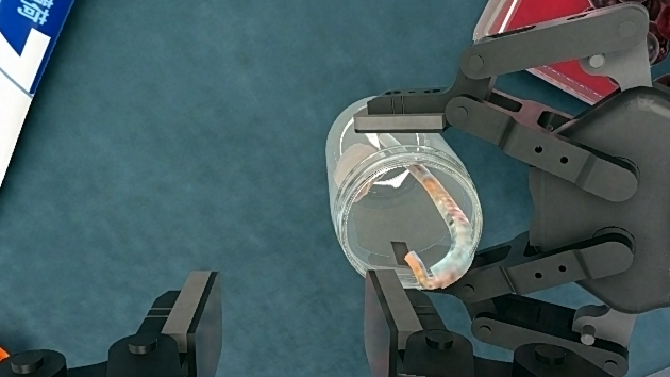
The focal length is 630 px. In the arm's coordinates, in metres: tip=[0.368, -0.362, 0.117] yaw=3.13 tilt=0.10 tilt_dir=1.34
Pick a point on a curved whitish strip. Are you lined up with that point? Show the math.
Curved whitish strip: at (462, 231)
Where the gripper would land: (300, 129)
Error right in the picture ≈ 0.061 m
Error up in the picture ≈ -0.012 m
Picture right, in the arm's axes = (cos(yaw), sin(yaw)) = (cos(3.13), sin(3.13)) = (-1.000, 0.012)
Picture up, in the arm's axes = (-sin(yaw), cos(yaw)) = (-0.012, -1.000)
Move = error right × picture right + error up × picture up = 0.061 × (-1.000, 0.012) + (-0.012) × (-0.012, -1.000) = (-0.061, 0.013) m
New position = tip + move = (0.368, -0.362) + (-0.061, 0.013) = (0.307, -0.349) m
Length of the move = √((-0.061)² + 0.013²) = 0.062 m
Lined up (within 0.02 m)? 0.062 ≥ 0.02, so no
